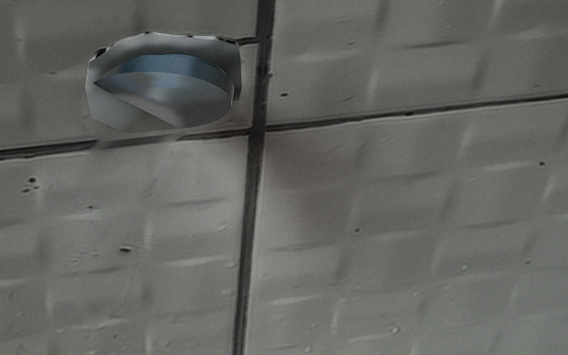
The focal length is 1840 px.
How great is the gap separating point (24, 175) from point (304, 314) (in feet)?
0.50

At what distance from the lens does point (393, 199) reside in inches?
25.14

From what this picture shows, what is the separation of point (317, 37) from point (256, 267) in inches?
5.28

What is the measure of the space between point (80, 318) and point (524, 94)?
0.19 meters

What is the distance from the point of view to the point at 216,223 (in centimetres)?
63.2

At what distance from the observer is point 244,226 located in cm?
63.7

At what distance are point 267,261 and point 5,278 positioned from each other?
93mm

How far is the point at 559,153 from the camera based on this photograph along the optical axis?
0.63 m

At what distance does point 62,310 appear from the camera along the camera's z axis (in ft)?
2.18

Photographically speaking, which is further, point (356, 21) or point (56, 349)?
point (56, 349)

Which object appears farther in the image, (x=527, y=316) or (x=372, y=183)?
(x=527, y=316)

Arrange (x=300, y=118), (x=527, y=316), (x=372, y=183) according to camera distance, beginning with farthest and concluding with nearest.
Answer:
(x=527, y=316) → (x=372, y=183) → (x=300, y=118)

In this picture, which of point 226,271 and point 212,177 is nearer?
point 212,177

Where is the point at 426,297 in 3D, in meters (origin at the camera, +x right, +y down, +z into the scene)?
(0.055, 0.046, 0.704)

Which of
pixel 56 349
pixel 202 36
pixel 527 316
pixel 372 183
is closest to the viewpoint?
pixel 202 36

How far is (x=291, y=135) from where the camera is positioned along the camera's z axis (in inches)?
23.40

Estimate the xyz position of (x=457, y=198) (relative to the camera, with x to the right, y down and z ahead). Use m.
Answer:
(0.061, 0.007, 0.645)

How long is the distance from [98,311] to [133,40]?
161 mm

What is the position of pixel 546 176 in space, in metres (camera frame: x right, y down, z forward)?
(0.092, 0.000, 0.643)

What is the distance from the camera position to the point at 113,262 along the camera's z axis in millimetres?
642

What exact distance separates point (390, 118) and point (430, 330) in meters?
0.16

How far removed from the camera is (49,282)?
64.6cm

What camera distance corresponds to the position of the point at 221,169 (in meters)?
0.60
